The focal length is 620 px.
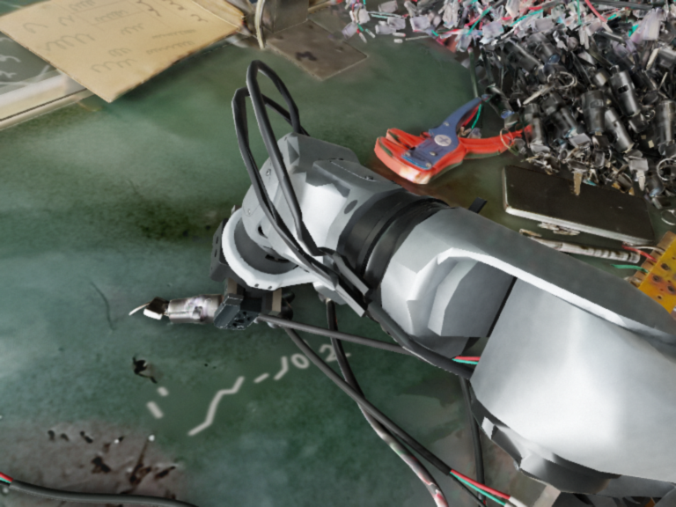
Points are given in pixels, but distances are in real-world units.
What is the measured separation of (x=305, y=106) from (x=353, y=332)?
33.1cm

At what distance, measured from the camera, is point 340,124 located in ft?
2.448

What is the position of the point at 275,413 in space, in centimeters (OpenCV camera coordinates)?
(-4.9, 12.7, 48.9)

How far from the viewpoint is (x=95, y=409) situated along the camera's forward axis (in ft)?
1.532

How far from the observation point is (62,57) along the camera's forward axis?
705 mm

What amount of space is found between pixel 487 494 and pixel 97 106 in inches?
22.43

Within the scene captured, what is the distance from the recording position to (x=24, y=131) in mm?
650

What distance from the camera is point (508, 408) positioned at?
21.7 centimetres

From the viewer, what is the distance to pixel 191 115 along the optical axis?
2.335 feet

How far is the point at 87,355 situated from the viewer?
19.50 inches

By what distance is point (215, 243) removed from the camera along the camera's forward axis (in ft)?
1.431

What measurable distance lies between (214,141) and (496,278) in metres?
0.500

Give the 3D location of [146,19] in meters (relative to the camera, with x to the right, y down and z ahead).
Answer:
(-0.244, -0.298, 0.785)

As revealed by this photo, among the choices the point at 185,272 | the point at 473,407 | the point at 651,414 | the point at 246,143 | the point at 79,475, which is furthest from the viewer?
the point at 185,272

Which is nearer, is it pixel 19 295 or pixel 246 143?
pixel 246 143

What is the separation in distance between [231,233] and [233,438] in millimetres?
165

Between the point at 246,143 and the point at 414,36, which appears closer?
the point at 246,143
